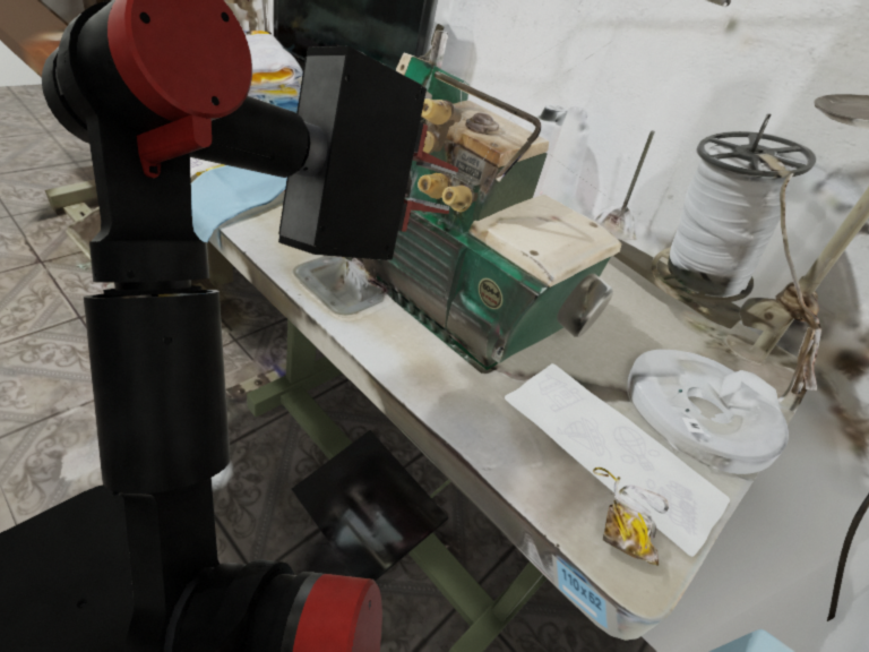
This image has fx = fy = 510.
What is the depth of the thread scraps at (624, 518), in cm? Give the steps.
Actual size ≈ 5.4 cm
Opposite edges: (612, 546), (639, 488)
Apparent size = √((639 − 612)² + (546 − 488)²) = 64 px
Distance = focal length × actual size ÷ apparent size = 510 × 5.4 ÷ 64 = 43.0 cm
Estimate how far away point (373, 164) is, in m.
0.384
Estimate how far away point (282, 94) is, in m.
0.976
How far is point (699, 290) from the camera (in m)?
0.667
